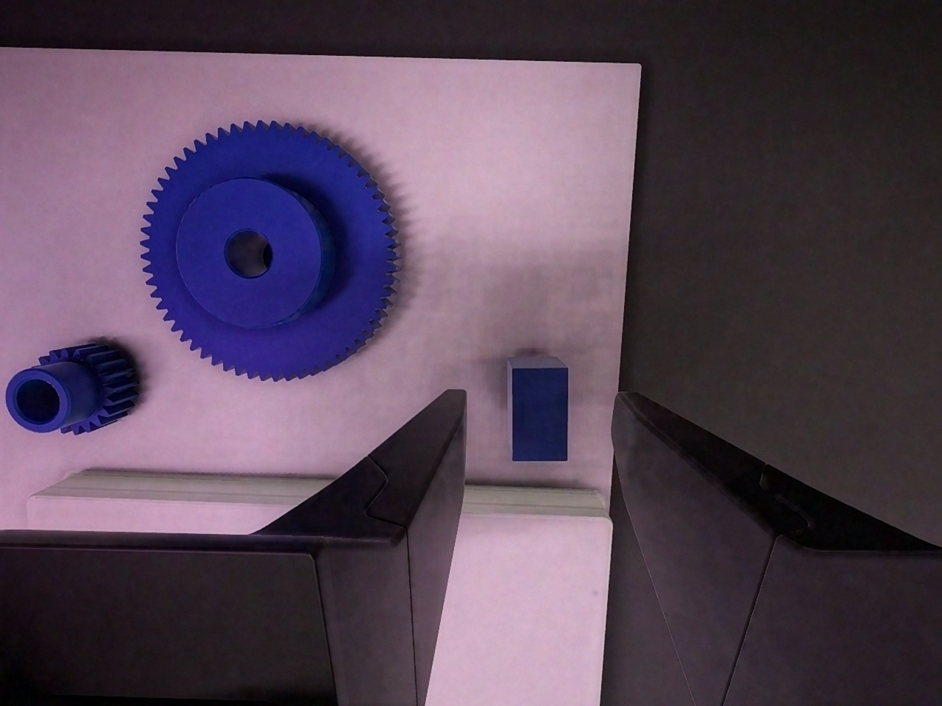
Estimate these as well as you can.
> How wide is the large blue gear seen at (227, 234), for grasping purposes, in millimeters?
approximately 63 millimeters
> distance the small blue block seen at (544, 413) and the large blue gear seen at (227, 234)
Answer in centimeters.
approximately 8.1 centimeters
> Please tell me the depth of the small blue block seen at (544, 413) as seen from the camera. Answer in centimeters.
approximately 11.5 centimeters
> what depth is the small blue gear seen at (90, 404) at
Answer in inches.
approximately 5.1 inches
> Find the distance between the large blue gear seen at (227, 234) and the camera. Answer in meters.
approximately 0.117 meters
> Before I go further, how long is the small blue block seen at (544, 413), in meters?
approximately 0.024 meters
